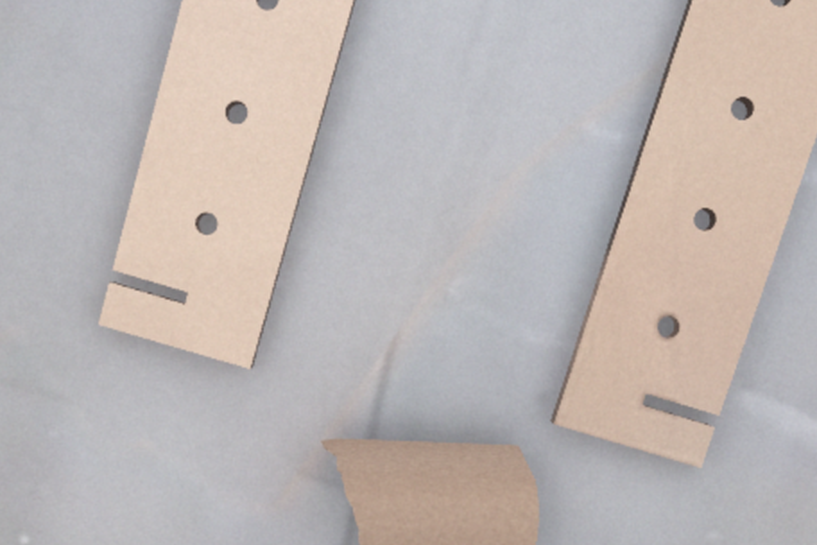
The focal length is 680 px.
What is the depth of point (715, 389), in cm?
14.9
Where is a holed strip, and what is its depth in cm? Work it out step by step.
Location: (726, 178)
Edges: (643, 137), (796, 189)
Apparent size = sqrt((796 - 643)^2 + (189 - 137)^2) = 162 px
Physical size: about 3.5 cm
Distance from the camera = focal length * physical size / apparent size = 680 * 3.5 / 162 = 14.7 cm
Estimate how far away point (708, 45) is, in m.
0.143
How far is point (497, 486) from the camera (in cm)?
13.3
